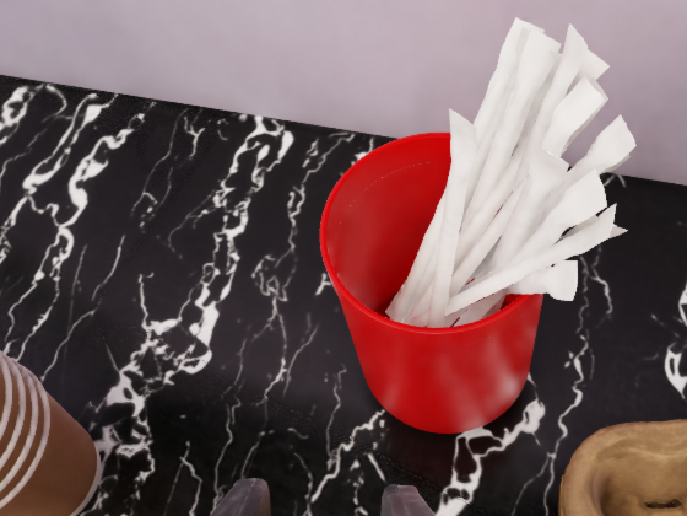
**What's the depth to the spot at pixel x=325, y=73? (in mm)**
496

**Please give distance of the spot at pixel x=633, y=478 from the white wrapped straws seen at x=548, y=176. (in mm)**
189

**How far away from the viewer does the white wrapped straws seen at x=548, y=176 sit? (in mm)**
248

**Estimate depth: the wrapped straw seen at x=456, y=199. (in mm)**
281

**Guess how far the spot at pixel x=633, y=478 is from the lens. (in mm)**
354

